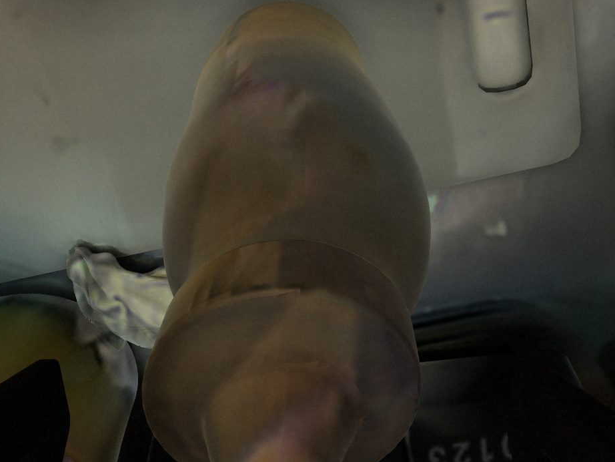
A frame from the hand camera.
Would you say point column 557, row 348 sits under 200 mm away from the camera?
Nope
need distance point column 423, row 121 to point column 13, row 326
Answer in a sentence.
Measured in 3D, the distance from point column 423, row 121 to point column 13, row 326 is 207 mm.
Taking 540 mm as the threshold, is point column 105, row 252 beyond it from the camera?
Nope
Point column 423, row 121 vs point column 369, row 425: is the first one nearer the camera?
Nope
